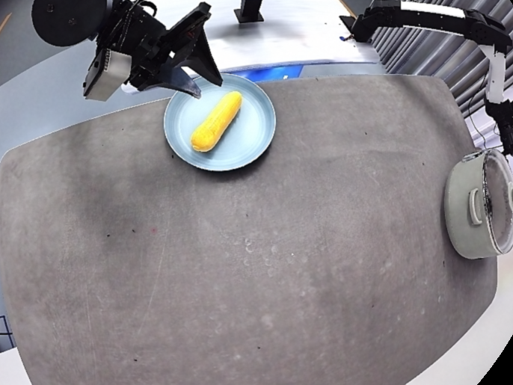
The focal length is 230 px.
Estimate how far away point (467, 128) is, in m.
0.423
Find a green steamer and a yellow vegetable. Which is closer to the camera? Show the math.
Green steamer: pixel (466, 188), depth ~ 28.3 cm
Yellow vegetable: pixel (203, 134), depth ~ 35.8 cm
Comparison: 28.3 < 35.8
Closer: green steamer
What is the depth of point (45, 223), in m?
0.356
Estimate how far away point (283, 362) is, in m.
0.287
